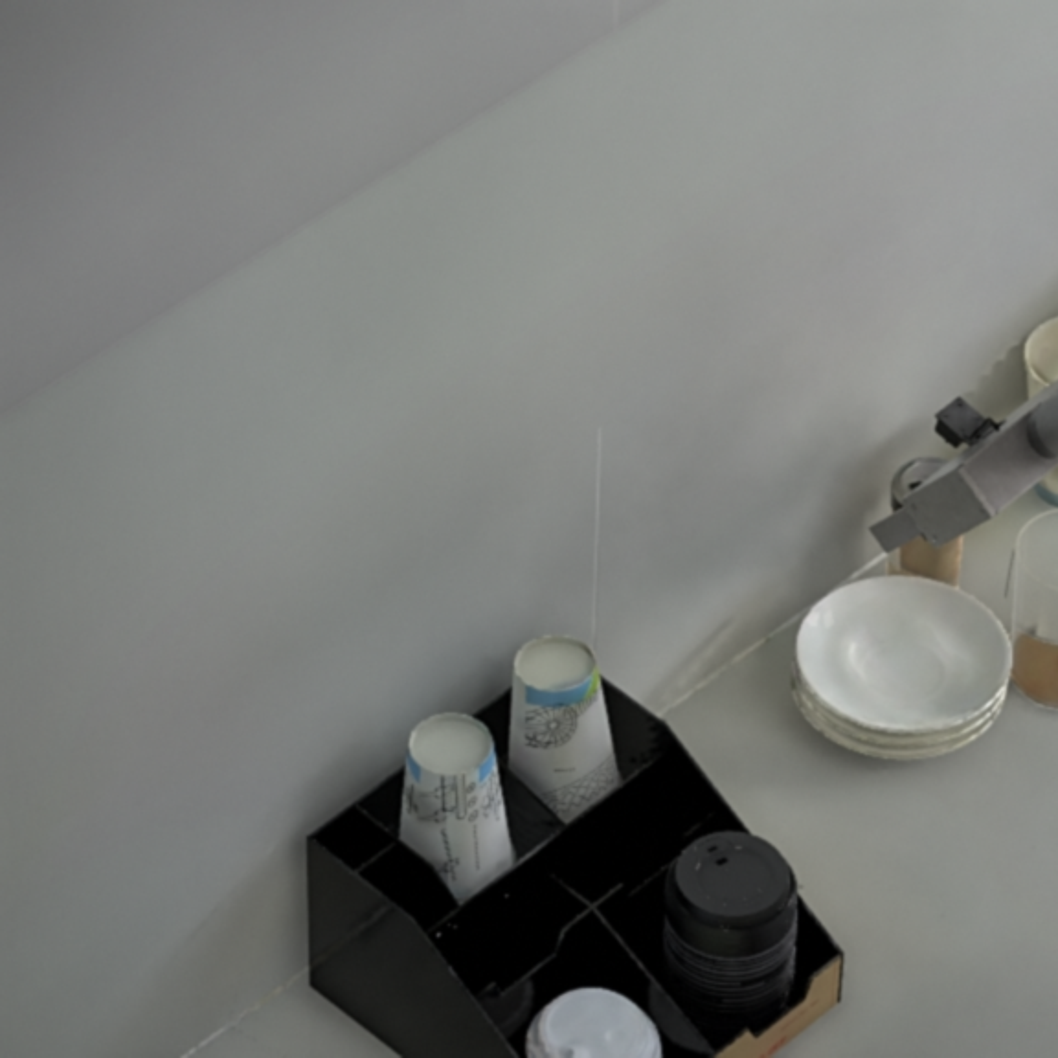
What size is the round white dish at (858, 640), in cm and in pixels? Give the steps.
Physical size ≈ 15.9 cm
Edges: (795, 653), (1012, 653)
Apparent size = 1012 - 795 = 217 px
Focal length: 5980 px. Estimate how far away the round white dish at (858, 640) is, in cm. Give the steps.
Distance = focal length * physical size / apparent size = 5980 * 15.9 / 217 = 438.2 cm
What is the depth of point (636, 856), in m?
4.236
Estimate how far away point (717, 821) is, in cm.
419.8
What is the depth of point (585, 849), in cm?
417.1
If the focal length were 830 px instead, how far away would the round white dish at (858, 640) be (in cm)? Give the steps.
Distance = focal length * physical size / apparent size = 830 * 15.9 / 217 = 60.8 cm
